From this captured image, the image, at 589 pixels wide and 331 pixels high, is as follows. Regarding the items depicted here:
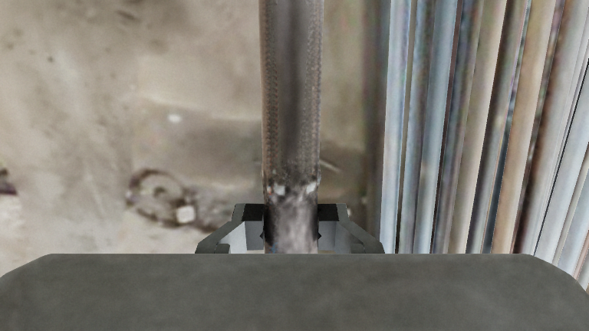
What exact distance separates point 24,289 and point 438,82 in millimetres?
211

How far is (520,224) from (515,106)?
0.083 m

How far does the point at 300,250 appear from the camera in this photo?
0.171 metres

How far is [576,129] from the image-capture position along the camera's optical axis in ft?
0.740

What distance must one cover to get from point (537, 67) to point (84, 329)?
0.234 metres

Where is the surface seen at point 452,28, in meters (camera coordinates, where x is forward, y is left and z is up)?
(0.192, -0.086, 0.075)

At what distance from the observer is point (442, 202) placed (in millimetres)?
227

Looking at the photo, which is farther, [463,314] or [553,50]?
[553,50]

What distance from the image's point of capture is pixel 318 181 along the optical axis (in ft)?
0.544

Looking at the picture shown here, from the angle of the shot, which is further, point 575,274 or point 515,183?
point 575,274

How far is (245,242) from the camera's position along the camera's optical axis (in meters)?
0.168

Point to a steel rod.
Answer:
(443, 35)

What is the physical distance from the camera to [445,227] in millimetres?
231

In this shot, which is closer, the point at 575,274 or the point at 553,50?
the point at 553,50

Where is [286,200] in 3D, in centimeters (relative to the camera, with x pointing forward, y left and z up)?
(16.1, 0.4, -1.6)

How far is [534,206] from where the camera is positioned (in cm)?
22.4

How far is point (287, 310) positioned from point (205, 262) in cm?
3.6

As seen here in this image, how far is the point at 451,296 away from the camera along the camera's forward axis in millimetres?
114
